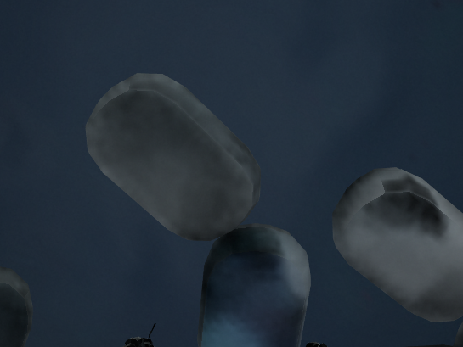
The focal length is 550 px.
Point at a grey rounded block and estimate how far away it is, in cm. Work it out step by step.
Location: (159, 131)
Endpoints: (106, 93), (241, 223)
Apparent size = √((241 - 106)² + (223 - 93)²) = 187 px
Physical size ≈ 3.2 cm
Depth = focal length · physical size / apparent size = 550 · 3.2 / 187 = 9.4 cm
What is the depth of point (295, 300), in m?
0.100
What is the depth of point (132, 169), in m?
0.092
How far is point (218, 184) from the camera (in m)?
0.092
